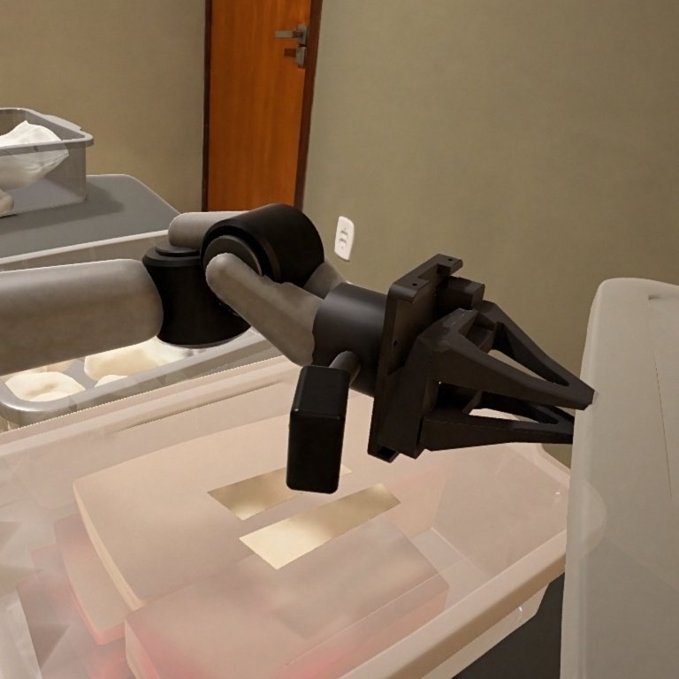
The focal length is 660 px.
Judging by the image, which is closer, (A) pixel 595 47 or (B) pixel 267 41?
(A) pixel 595 47

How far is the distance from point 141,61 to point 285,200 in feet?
2.58

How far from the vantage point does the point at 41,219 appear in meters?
1.11

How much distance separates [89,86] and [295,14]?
0.85m

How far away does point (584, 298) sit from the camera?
1.40 metres

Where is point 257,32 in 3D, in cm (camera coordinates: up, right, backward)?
(105.1, -28.0, -224.7)

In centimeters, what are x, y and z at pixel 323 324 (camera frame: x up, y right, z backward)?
(0.8, -0.9, -35.0)

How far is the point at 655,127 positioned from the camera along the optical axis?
1.21 metres

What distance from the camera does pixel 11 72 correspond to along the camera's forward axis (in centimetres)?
222.4

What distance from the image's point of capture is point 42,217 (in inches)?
44.03

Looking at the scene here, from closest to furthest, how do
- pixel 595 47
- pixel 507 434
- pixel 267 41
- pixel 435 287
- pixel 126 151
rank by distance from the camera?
pixel 507 434
pixel 435 287
pixel 595 47
pixel 267 41
pixel 126 151

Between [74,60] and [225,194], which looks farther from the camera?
[225,194]

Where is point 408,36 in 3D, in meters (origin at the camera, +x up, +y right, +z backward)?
(0.766, 0.176, -1.661)

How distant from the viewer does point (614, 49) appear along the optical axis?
1240 millimetres

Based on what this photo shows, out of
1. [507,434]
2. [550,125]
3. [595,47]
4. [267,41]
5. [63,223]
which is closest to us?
[507,434]

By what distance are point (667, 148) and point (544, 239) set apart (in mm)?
318

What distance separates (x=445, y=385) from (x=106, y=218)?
3.108 ft

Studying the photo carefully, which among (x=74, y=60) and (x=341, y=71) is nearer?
(x=341, y=71)

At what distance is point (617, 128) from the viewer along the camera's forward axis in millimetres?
1265

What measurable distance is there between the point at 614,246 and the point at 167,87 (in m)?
1.91

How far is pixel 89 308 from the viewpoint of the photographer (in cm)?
37.7

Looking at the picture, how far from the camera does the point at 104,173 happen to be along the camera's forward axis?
2561 millimetres

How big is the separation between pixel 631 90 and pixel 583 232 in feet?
0.93
